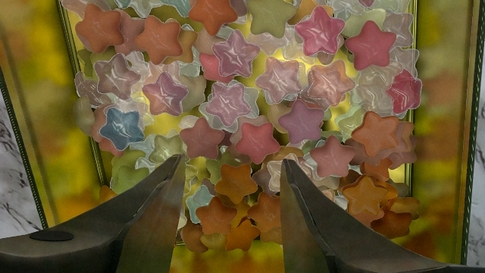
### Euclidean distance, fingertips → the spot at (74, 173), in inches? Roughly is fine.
About 3 inches

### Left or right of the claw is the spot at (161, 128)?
Left

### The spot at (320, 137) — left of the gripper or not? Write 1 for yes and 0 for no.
0

